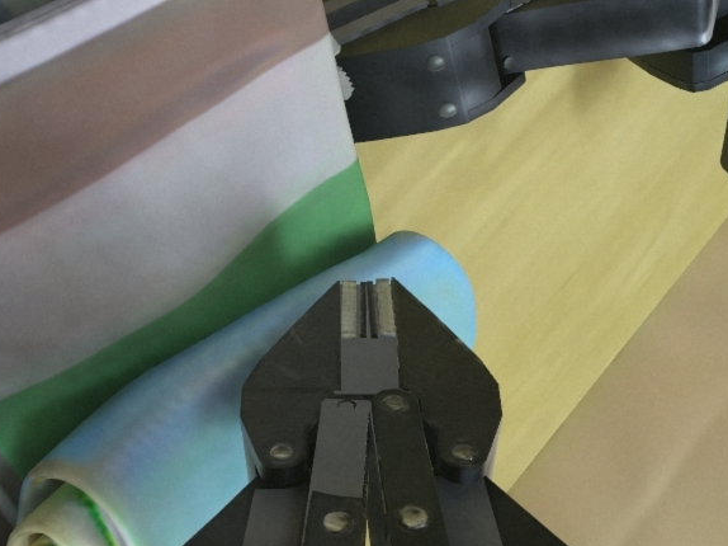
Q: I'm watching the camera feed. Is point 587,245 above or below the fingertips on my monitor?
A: Point 587,245 appears above the fingertips in the image.
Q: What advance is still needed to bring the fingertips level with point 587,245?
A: About 8.9 in, forward only.
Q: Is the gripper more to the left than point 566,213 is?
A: yes
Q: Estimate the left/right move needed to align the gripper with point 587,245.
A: It comes to 4.6 in to the right.
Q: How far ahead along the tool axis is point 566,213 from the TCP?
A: About 8.2 in along the axis.
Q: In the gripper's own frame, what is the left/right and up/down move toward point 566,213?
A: Move 3.9 in to the right and 3.0 in down.
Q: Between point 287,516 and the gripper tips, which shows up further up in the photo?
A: In the photo, the gripper tips appear further up.
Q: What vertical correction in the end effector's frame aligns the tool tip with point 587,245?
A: Shift 4.0 in down.
